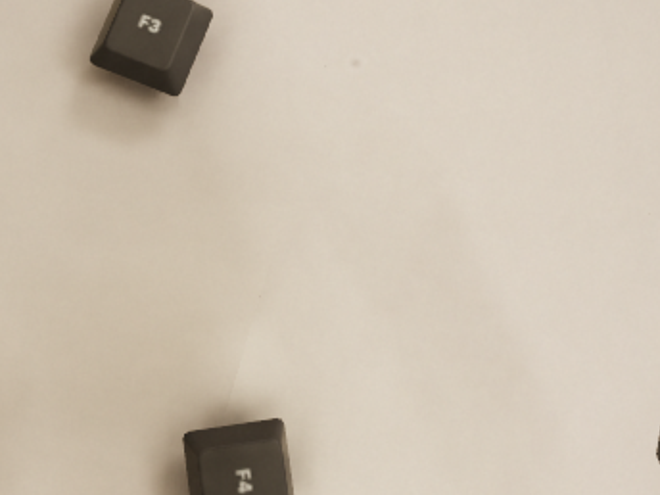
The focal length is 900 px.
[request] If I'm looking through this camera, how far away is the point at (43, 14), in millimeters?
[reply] 171
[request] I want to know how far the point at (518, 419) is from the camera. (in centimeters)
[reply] 17.5
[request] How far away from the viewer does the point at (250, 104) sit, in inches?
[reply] 6.8
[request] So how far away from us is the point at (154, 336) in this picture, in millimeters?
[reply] 168
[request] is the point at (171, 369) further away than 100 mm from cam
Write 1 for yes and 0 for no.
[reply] 1
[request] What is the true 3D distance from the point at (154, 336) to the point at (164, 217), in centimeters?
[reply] 2.3
